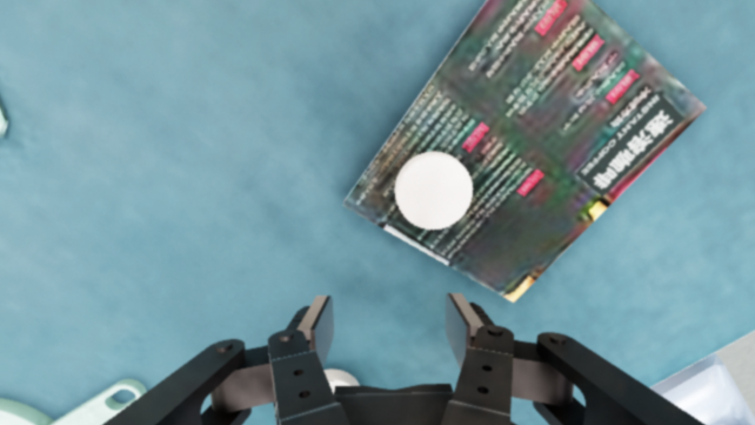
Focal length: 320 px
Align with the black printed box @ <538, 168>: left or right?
That's right.
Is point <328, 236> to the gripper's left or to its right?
It's left for point <328, 236>.
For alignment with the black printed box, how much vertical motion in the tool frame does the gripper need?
Moving 69mm up aligns it.
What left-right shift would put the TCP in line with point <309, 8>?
It comes to 37mm to the left.
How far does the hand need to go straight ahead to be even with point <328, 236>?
Around 44mm forward.
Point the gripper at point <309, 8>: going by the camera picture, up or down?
Shift up, then it points at point <309, 8>.
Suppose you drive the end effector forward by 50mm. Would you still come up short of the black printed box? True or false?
False
